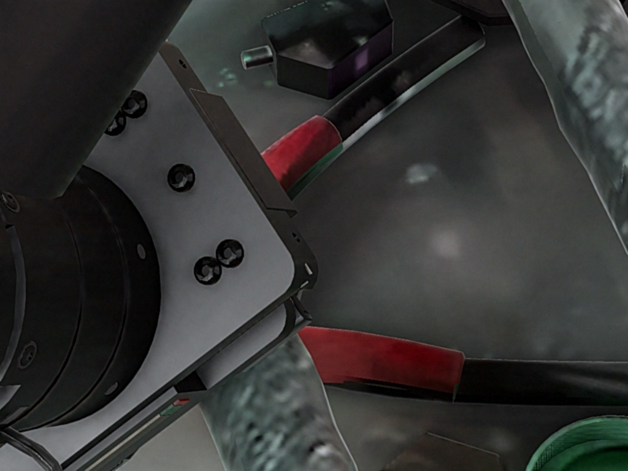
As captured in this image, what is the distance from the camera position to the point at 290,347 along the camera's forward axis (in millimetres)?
452

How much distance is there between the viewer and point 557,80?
19.80 inches

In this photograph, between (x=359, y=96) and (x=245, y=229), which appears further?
(x=359, y=96)

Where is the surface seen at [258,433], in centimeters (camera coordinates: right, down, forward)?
(-1.3, 4.6, 43.7)

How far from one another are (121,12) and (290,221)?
0.106m

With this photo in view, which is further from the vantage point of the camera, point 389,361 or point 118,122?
point 389,361

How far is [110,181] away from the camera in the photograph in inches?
15.33

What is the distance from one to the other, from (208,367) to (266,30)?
0.225 m

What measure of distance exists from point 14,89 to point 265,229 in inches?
3.89

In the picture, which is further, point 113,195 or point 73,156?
point 113,195

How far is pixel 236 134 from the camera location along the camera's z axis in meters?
0.394

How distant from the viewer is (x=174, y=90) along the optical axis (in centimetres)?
38.6

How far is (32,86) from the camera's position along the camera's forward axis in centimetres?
28.8

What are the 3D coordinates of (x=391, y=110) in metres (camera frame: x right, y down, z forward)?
(0.025, -0.040, 0.599)

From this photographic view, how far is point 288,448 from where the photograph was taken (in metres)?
0.434

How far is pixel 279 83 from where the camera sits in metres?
0.613
